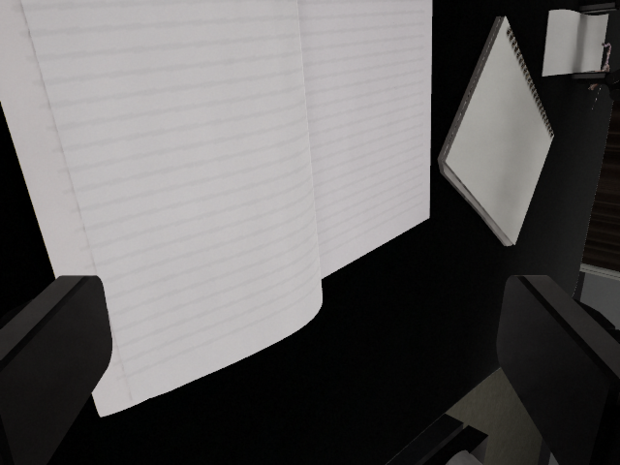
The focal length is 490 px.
closest to cam between the white spiral notebook at pixel (496, 127) and the white bookmark at pixel (568, 45)? Tell me briefly.
That's the white spiral notebook.
i need the depth for the point at (67, 329)
Tell me briefly.
That's 8.8 cm.
Do you think the point at (141, 429) or the point at (336, 102) is closer to the camera? Tell me briefly.
That would be the point at (141, 429).
Can you tell how far the point at (23, 233) is from the camera? Tell me briefly.
Estimated at 19.2 cm.
How much distance separates the camera from the point at (524, 52)? Tell me briefly.
It's 49.2 cm away.
